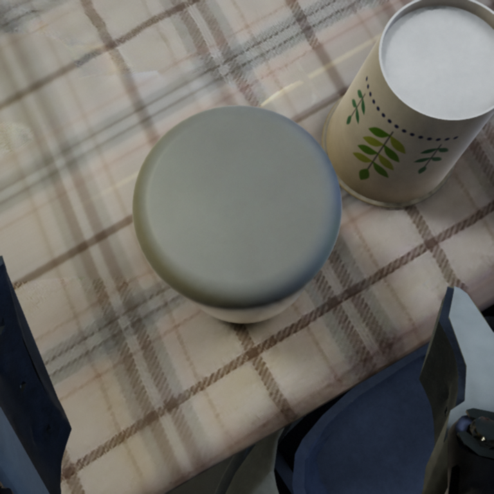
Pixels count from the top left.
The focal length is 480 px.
Operator: Identify the one nearer the gripper fingertips: the spot at [485, 304] or the cup at [256, 184].
Robot: The cup at [256, 184]
Operator: Identify the one nearer the gripper fingertips: the spot at [332, 375] or the spot at [404, 417].
Robot: The spot at [332, 375]
